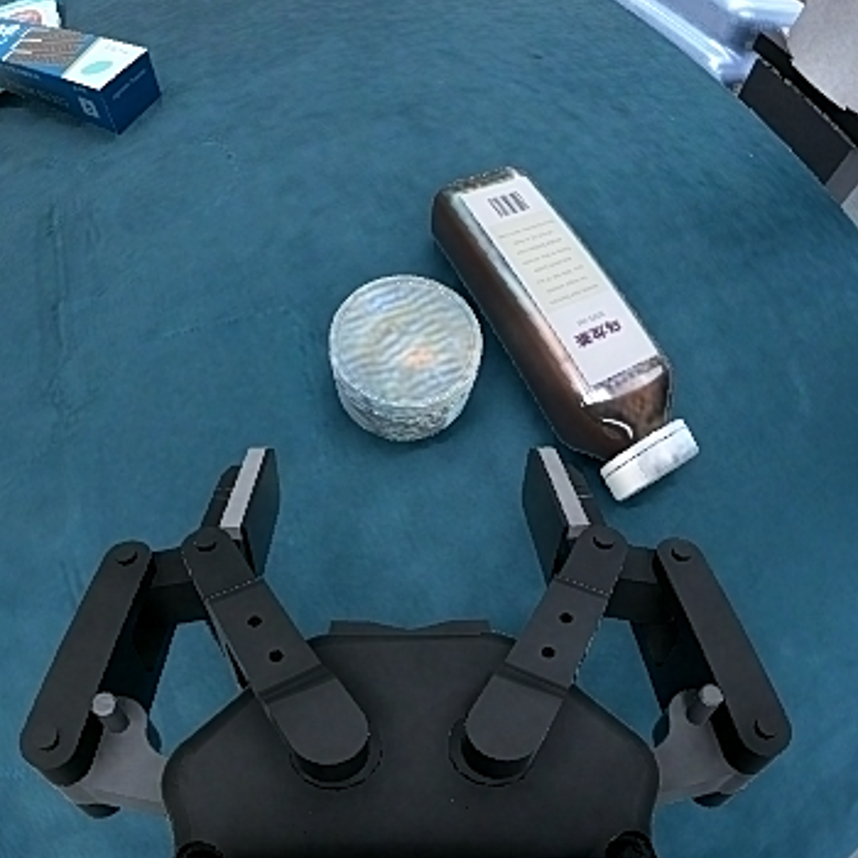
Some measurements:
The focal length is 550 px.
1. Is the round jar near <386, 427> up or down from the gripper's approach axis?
Down
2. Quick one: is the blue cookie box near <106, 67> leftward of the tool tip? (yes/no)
Yes
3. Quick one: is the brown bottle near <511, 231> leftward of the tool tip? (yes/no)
No
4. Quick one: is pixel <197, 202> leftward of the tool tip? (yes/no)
Yes
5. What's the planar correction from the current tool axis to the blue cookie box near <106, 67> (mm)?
Left by 195 millimeters; up by 157 millimeters
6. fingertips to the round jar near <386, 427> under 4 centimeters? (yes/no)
No
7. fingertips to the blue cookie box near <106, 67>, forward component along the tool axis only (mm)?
229 millimeters
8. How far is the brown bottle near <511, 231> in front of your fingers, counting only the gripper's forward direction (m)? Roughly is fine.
0.10 meters
